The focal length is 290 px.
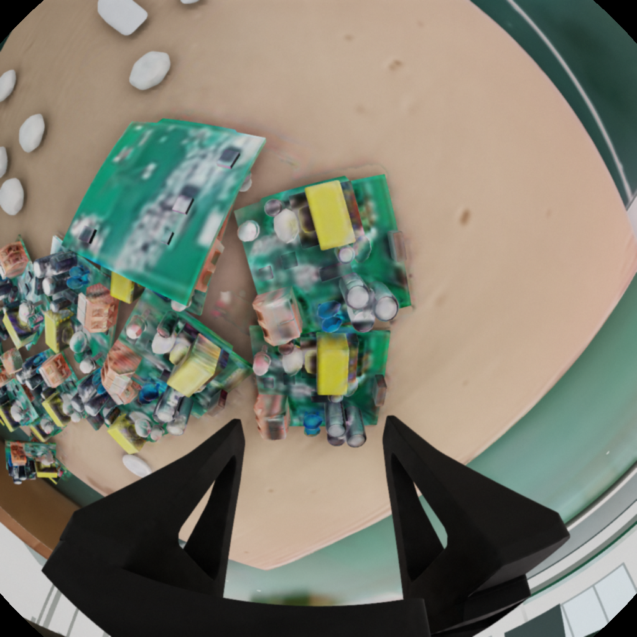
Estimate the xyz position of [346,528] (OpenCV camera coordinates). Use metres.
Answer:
(0.019, 0.140, 0.158)

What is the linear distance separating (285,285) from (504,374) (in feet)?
0.335

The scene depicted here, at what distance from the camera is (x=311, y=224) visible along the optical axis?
7.6cm

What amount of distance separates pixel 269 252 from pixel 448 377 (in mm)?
85

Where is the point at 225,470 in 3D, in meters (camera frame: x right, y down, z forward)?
(-0.034, 0.056, 0.094)

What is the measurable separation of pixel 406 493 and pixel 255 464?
7.8 cm

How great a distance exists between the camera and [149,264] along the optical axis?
5.9cm

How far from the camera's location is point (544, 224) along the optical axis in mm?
84

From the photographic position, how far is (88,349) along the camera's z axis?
9.9 centimetres

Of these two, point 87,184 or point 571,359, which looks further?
point 571,359

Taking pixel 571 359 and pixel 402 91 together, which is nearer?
pixel 402 91

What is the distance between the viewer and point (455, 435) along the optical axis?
0.123 metres

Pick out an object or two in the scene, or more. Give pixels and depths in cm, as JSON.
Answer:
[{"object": "green circuit board", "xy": [180, 350], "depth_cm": 8.5}]

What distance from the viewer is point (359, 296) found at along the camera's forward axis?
7.6cm

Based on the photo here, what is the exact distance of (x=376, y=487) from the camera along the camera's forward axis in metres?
0.138

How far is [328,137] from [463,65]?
0.058m

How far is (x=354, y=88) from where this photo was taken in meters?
0.070

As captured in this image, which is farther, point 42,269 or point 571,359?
point 571,359
